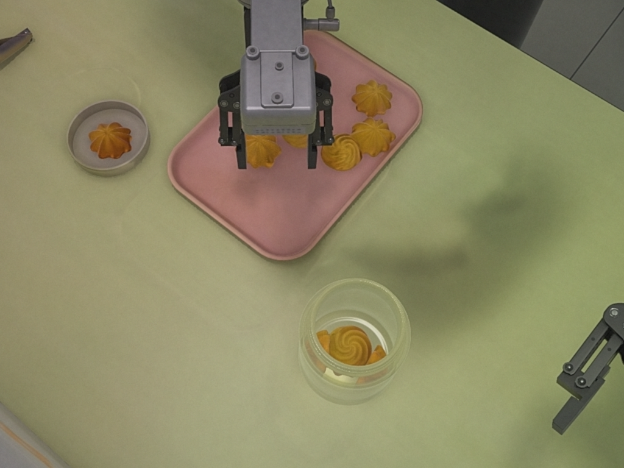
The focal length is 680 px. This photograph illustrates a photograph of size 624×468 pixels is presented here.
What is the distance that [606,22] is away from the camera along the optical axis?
167.7 cm

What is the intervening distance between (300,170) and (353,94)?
0.346ft

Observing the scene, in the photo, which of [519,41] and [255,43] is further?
[519,41]

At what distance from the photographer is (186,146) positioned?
26.53 inches

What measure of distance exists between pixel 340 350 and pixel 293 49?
27.1cm

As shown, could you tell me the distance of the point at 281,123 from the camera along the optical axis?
0.387 meters

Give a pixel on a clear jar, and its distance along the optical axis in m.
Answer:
(340, 388), 0.510 m

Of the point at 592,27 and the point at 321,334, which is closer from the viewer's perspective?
the point at 321,334

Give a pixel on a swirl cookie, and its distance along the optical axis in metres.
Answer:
(343, 147), 0.663 metres

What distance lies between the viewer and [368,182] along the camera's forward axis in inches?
25.83

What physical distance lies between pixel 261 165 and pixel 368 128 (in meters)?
0.113

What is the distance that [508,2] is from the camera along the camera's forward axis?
0.766 metres

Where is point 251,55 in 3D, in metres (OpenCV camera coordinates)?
(-0.034, -0.102, 0.386)

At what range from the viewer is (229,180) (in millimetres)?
664

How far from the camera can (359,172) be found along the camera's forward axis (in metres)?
0.670

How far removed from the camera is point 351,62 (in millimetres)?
720

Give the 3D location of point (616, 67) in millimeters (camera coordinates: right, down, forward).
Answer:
(733, -399, 1625)

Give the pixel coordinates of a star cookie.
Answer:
(372,144)

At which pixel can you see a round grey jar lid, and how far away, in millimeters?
[131, 121], 687 millimeters

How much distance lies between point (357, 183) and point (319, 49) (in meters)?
0.165
